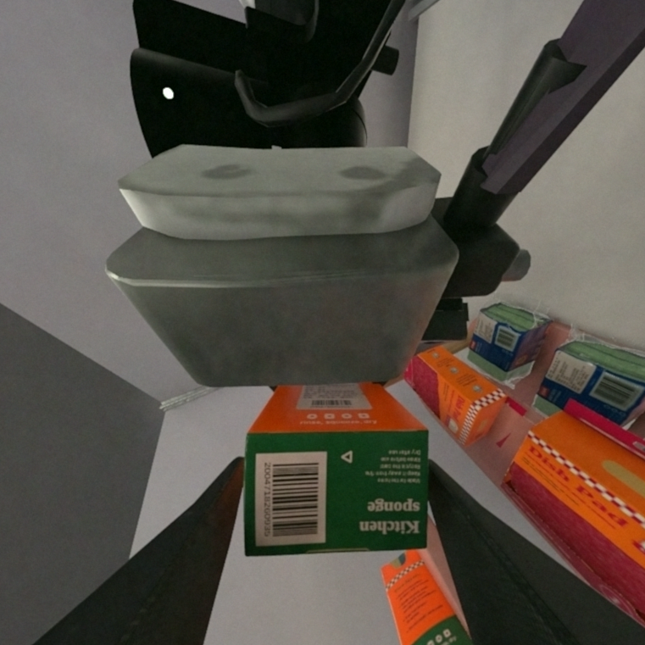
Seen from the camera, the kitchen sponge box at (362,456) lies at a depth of 7.5 centimetres.
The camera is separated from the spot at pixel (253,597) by 37.8 centimetres.
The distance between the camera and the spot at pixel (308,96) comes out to 10.5 centimetres.
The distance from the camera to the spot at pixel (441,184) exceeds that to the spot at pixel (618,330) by 14.9 centimetres.
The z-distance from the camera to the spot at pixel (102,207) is 36.6 centimetres.
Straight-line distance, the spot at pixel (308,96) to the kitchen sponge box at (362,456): 17.7 centimetres.
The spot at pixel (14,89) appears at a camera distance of 26.9 centimetres.
